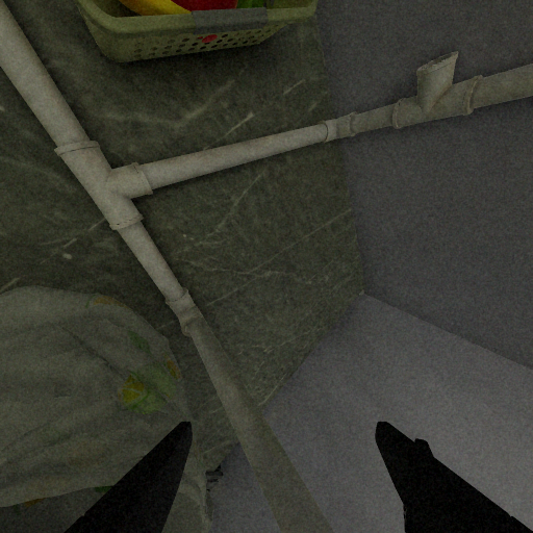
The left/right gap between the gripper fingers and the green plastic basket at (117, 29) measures 10 cm to the left.
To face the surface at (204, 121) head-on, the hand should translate 8 cm to the left and 21 cm up.
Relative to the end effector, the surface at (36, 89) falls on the left.
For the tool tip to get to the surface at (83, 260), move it 21 cm to the left, 4 cm up and 15 cm forward.
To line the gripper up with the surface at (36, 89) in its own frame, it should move 18 cm to the left and 18 cm up.
